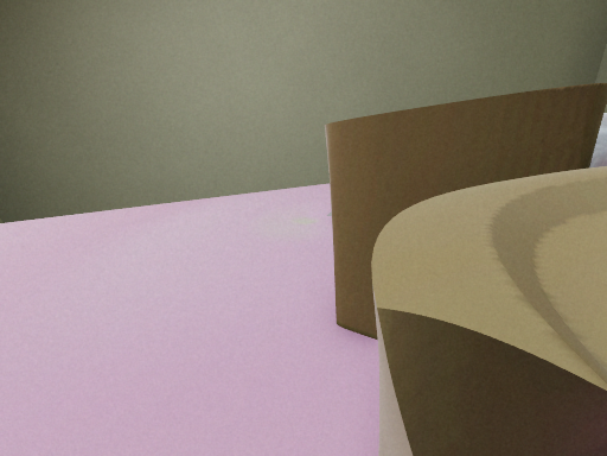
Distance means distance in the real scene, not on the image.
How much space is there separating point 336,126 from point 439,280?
0.234ft

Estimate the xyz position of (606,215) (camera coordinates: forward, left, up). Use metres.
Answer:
(0.035, -0.046, 0.002)

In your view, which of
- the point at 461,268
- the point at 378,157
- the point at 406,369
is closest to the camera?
the point at 461,268

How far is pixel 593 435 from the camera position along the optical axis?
0.06 meters

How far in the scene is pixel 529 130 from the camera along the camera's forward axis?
53 mm

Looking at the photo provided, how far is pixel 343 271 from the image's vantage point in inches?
3.88

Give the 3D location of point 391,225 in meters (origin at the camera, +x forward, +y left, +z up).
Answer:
(0.030, -0.012, 0.000)

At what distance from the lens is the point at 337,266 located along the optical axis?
0.330 ft

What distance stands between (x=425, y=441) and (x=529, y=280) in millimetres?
50

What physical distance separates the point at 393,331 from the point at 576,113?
0.06 metres

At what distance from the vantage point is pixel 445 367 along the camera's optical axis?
0.05 metres

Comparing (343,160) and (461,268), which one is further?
(343,160)

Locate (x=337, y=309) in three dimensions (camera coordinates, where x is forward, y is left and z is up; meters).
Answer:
(0.109, -0.016, -0.038)

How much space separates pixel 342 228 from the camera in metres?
0.09

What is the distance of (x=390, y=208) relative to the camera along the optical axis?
75 millimetres

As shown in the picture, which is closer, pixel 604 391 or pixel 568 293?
pixel 568 293

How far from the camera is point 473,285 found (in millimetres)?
17

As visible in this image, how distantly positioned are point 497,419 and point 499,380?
11 mm

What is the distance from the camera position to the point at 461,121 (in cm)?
5.7

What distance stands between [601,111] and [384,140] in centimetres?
4.9

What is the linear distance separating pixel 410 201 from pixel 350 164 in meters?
0.02

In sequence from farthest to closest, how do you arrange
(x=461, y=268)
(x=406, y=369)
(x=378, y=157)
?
(x=378, y=157) → (x=406, y=369) → (x=461, y=268)

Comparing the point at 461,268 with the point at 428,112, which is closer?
the point at 461,268
